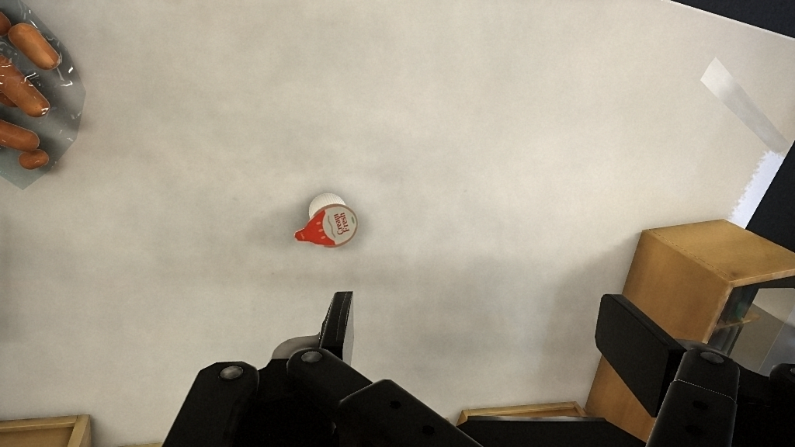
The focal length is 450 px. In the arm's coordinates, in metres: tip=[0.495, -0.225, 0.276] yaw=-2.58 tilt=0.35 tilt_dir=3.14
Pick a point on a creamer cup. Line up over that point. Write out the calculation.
Creamer cup: at (328, 230)
Where the gripper would land: (356, 149)
Gap right in the image ~ -0.028 m
Gap up in the image ~ -0.048 m
Image right, in the arm's axes = (cos(yaw), sin(yaw)) = (cos(-2.58), sin(-2.58)) = (-0.846, -0.533)
Image up, in the arm's axes = (-sin(yaw), cos(yaw)) = (0.533, -0.846)
Move = gap right * image right + gap up * image up = -0.028 * (-0.846, -0.533) + (-0.048) * (0.533, -0.846) = (-0.002, 0.056) m
Target = tip + move = (0.495, -0.225) + (-0.002, 0.056) = (0.493, -0.169) m
Distance to move = sqrt((-0.002)**2 + 0.056**2) = 0.056 m
Lined up before the move (within 0.02 m)? 0.056 >= 0.02, so no
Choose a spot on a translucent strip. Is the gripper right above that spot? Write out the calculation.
Translucent strip: at (741, 98)
Where the gripper would land: (356, 149)
Gap right in the image ~ 0.364 m
Gap up in the image ~ 0.024 m
Image right, in the arm's axes = (cos(yaw), sin(yaw)) = (cos(-2.58), sin(-2.58)) = (-0.846, -0.533)
Image up, in the arm's axes = (-sin(yaw), cos(yaw)) = (0.533, -0.846)
Move = gap right * image right + gap up * image up = 0.364 * (-0.846, -0.533) + 0.024 * (0.533, -0.846) = (-0.295, -0.214) m
Target = tip + move = (0.495, -0.225) + (-0.295, -0.214) = (0.200, -0.439) m
Distance to move = sqrt((-0.295)**2 + (-0.214)**2) = 0.364 m
Lined up (within 0.02 m)? 0.364 >= 0.02, so no
